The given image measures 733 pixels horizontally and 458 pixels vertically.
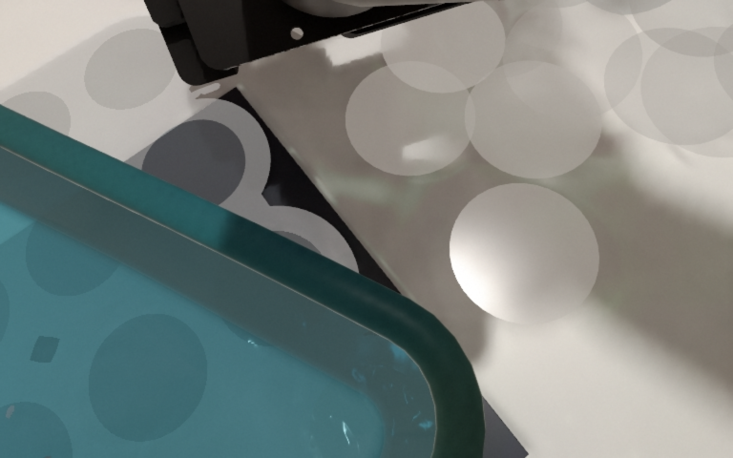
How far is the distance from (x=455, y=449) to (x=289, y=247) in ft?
0.199

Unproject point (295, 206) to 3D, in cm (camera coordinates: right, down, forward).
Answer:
(-3.3, -1.0, 21.0)

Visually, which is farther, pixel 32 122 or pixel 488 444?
pixel 488 444

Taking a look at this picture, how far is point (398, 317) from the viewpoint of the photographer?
0.357 ft

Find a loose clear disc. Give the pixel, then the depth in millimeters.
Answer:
[408, 124], 218 millimeters

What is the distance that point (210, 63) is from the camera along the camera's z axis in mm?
143

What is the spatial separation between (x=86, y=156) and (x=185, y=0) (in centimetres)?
5.5

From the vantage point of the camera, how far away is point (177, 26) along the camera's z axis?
0.164 metres

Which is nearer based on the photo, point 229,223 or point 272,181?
point 229,223

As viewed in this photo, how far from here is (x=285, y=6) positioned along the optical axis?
141 mm

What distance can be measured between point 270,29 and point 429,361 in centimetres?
10.9

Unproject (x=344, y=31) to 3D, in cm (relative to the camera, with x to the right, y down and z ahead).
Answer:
(-0.7, -6.3, 14.5)

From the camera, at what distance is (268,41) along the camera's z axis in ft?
0.470

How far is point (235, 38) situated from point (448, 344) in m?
0.111

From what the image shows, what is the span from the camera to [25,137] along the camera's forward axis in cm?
13.0

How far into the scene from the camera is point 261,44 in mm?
143

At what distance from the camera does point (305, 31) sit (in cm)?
14.4

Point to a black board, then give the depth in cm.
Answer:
(288, 184), 21.3 cm
